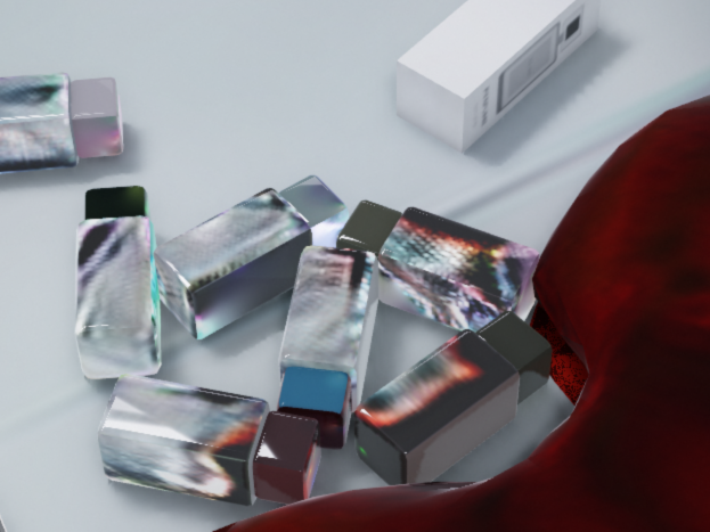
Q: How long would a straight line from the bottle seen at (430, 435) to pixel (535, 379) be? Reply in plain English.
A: 7.1 cm
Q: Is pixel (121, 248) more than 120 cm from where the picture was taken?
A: No
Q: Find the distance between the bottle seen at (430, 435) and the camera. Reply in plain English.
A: Depth: 83.3 cm.
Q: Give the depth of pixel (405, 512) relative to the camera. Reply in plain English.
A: Estimated at 79.1 cm.
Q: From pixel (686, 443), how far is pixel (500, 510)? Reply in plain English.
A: Roughly 8.3 cm.
